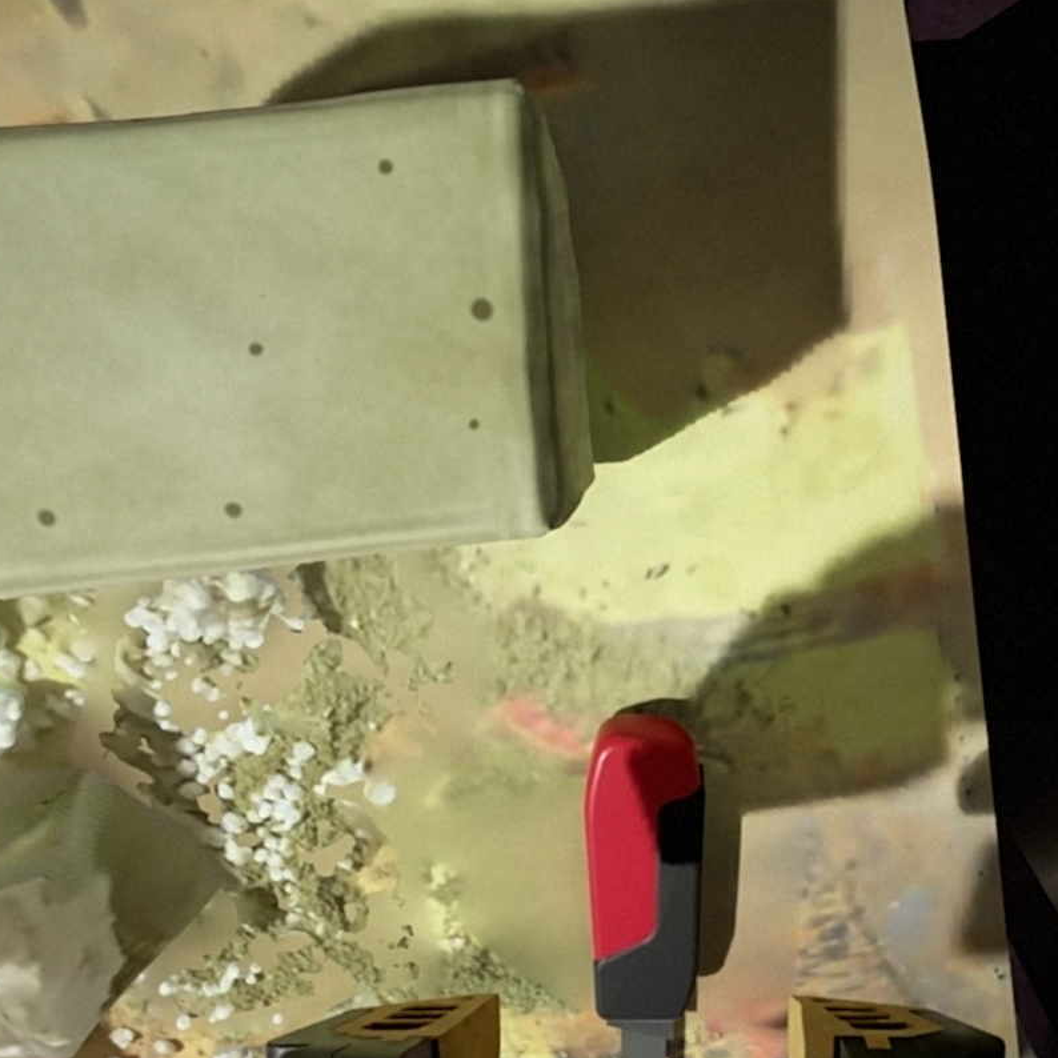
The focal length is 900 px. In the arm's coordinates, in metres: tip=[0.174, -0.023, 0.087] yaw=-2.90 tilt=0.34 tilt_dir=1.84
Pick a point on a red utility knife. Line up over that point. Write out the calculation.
Red utility knife: at (657, 968)
Spot straight below the gripper: (646, 879)
Gap right in the image ≈ 0.003 m
Gap up in the image ≈ -0.031 m
Image right, in the arm's axes = (cos(yaw), sin(yaw)) = (cos(-2.90), sin(-2.90)) = (-0.971, -0.239)
Image up, in the arm's axes = (-sin(yaw), cos(yaw)) = (0.239, -0.971)
Move = gap right × image right + gap up × image up = 0.003 × (-0.971, -0.239) + (-0.031) × (0.239, -0.971) = (-0.010, 0.029) m
New position = tip + move = (0.174, -0.023) + (-0.010, 0.029) = (0.164, 0.006) m
Distance to move = √((-0.010)² + 0.029²) = 0.031 m
Lined up already (within 0.02 m)? 0.031 ≥ 0.02, so no
